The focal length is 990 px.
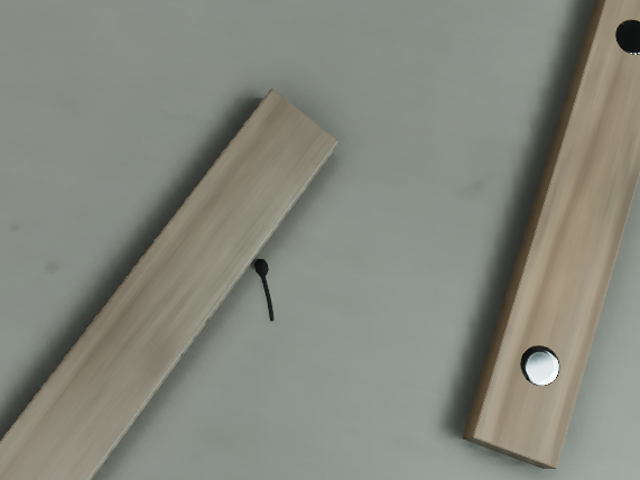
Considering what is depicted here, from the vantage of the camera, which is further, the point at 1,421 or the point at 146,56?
the point at 146,56

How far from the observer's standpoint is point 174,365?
18.6 centimetres

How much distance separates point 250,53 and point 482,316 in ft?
0.239

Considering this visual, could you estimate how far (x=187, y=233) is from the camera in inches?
7.55

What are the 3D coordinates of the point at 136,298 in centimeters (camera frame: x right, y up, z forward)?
(-3.5, -1.1, 18.7)

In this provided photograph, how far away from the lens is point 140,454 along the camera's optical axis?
188 mm

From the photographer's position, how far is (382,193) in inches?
8.19

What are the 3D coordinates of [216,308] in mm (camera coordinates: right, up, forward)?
(-20, -14, 194)

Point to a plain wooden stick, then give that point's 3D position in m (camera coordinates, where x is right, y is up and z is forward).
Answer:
[50,465], at (-0.049, -0.041, 0.178)

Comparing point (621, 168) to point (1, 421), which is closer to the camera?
point (1, 421)

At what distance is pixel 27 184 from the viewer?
195 millimetres

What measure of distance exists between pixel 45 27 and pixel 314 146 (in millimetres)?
61

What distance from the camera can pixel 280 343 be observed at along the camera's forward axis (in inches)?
7.77

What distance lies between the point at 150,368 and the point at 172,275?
0.018 meters

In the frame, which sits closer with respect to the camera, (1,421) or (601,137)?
(1,421)

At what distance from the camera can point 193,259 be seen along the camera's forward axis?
0.191m

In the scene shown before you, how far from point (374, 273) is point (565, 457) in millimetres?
53

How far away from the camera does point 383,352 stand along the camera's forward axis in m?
0.201
